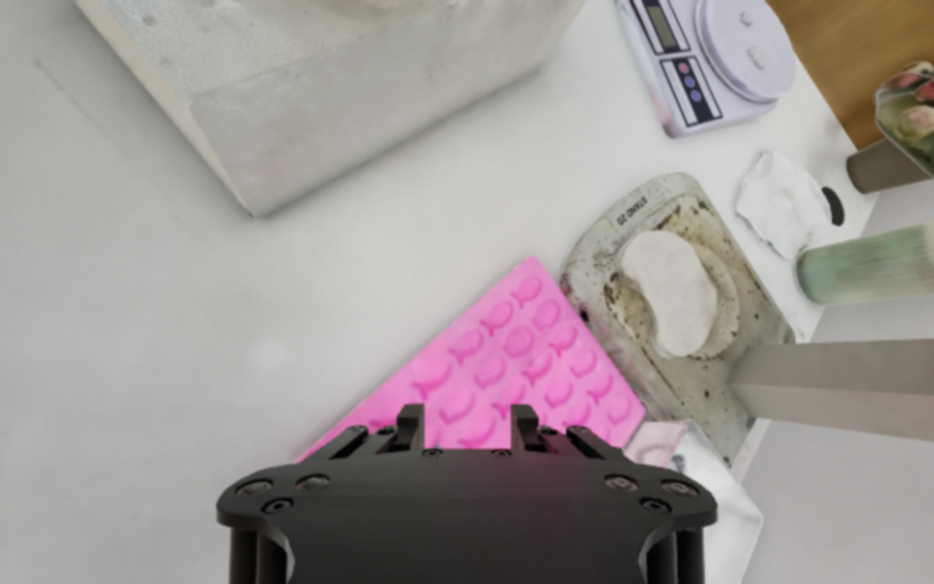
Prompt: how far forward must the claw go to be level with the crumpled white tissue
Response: 22.6 cm

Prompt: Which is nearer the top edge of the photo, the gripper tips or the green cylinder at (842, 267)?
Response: the green cylinder at (842, 267)

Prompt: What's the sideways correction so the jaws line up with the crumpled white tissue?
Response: right by 33.2 cm

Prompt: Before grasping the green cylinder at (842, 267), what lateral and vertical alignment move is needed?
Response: right by 37.6 cm, then up by 8.9 cm

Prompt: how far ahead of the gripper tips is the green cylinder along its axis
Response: 20.6 cm

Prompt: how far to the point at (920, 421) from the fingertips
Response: 26.9 cm

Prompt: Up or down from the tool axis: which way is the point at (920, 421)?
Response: down

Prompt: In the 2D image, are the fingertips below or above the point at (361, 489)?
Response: above

